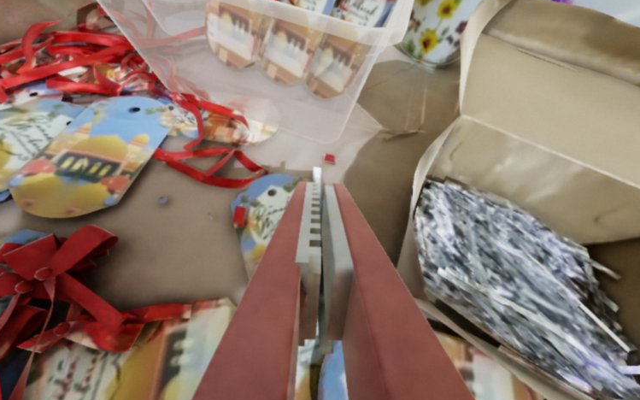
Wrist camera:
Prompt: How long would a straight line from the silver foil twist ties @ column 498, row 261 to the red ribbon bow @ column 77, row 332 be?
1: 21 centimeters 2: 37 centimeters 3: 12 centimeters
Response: 1

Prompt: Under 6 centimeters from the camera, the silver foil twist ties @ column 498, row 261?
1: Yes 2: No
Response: 2

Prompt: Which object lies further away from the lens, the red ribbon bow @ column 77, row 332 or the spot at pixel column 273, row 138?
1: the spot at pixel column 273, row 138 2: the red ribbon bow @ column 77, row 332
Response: 1

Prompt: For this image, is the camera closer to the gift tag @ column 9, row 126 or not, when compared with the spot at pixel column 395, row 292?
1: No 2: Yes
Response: 1

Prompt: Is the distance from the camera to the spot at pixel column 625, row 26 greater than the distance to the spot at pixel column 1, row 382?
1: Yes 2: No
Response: 1

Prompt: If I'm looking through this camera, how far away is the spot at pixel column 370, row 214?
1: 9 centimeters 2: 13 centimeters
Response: 2

